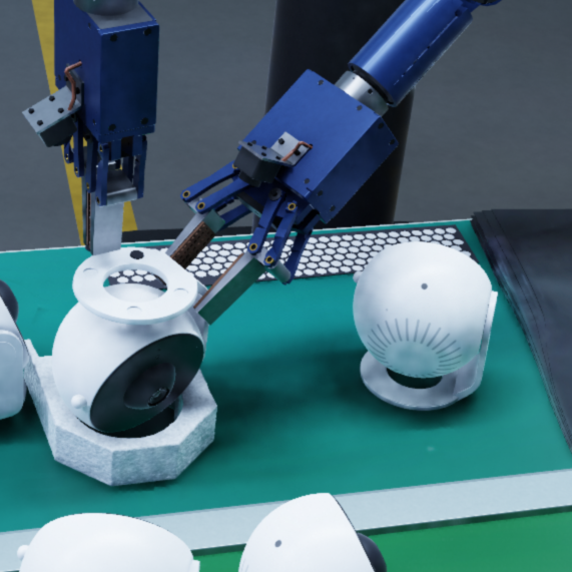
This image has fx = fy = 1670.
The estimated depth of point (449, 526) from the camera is 4 feet.
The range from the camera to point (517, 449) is 4 feet.
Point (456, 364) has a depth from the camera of 4 feet.
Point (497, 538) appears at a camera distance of 4 feet.
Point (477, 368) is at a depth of 4 feet.
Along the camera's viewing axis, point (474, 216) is 5 feet out.
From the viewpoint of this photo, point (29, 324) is 4 feet away.
